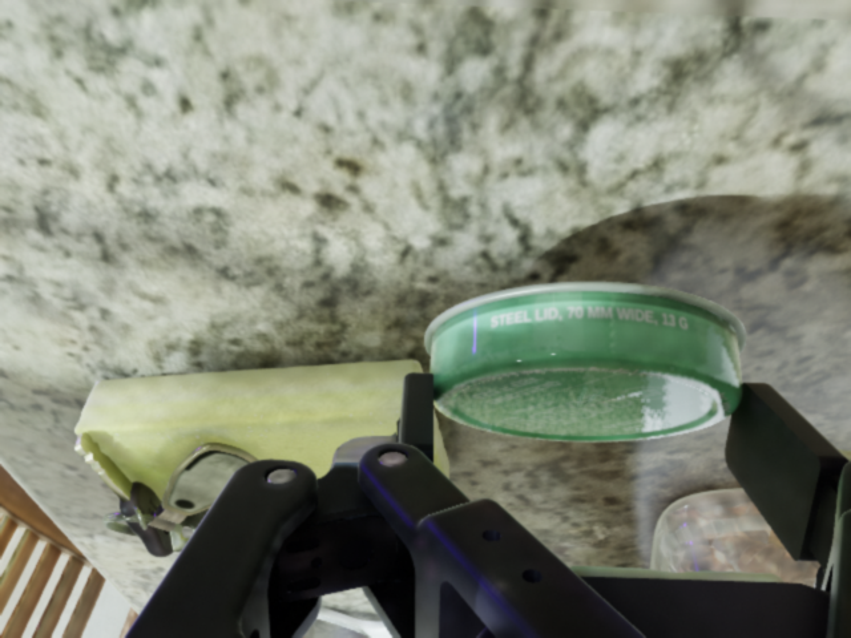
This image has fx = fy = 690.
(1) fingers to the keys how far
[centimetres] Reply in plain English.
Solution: roughly 15.9 centimetres
